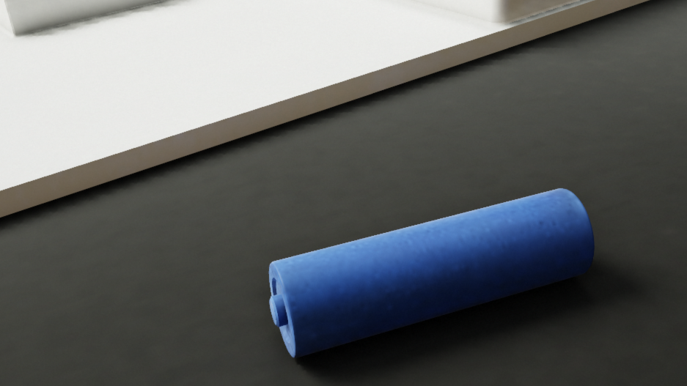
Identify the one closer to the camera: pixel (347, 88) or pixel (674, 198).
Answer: pixel (674, 198)
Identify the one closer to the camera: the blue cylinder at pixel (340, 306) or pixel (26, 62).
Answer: blue cylinder at pixel (340, 306)
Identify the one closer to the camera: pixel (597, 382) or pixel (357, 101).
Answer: pixel (597, 382)
